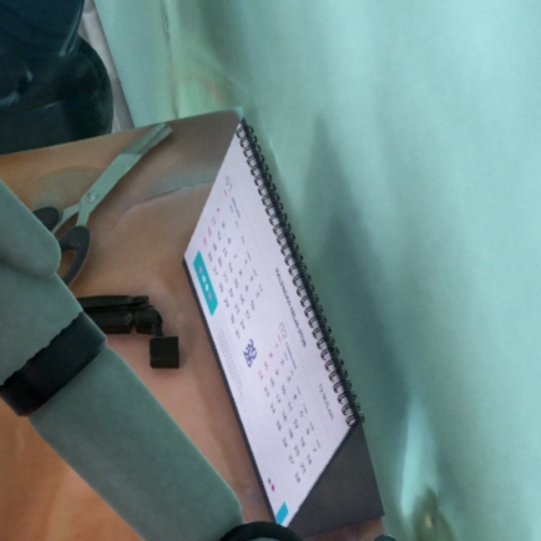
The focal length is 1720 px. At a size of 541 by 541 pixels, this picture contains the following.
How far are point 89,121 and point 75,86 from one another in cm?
7.1

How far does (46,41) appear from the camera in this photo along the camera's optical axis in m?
1.45

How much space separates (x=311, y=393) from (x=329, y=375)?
0.04m

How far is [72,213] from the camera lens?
1392 mm

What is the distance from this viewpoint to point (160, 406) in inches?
36.67

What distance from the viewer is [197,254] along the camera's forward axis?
134.2 cm

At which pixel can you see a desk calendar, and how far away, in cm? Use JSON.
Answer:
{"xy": [299, 493], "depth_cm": 121.1}

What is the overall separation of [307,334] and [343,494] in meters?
0.13

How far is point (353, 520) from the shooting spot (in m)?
1.27

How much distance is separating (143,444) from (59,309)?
0.08 m

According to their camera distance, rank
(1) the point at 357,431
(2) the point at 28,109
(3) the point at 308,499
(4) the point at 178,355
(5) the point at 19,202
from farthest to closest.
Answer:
(2) the point at 28,109 → (4) the point at 178,355 → (3) the point at 308,499 → (1) the point at 357,431 → (5) the point at 19,202

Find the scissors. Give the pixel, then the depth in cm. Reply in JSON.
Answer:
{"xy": [120, 163], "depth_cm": 141.7}

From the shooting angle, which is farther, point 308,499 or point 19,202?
point 308,499

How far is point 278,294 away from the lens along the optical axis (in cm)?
120.6

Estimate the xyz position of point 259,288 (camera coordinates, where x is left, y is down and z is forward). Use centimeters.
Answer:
(0.8, 1.3, 123.6)

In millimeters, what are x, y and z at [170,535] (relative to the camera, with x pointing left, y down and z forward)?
(54, 141, 918)

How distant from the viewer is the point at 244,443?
1303 millimetres

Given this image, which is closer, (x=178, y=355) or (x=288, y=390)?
(x=288, y=390)

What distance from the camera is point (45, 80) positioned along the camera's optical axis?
1.50m
